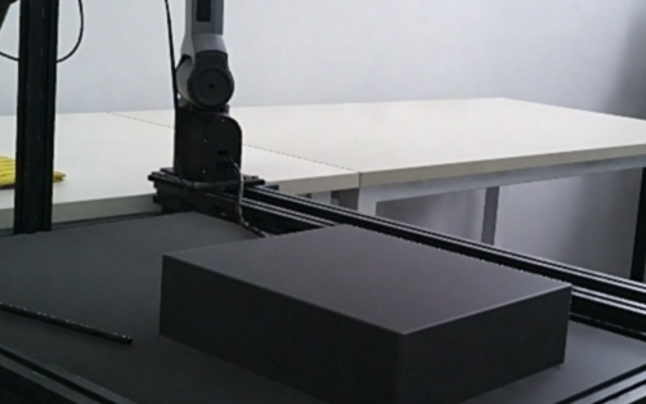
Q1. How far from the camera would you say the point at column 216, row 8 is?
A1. 4.8 ft

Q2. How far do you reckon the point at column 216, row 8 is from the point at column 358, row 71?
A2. 4.3 ft

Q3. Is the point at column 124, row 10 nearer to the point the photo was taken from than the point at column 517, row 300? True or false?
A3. false

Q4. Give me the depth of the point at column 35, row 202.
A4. 4.2 ft

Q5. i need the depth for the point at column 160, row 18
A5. 7.6 ft

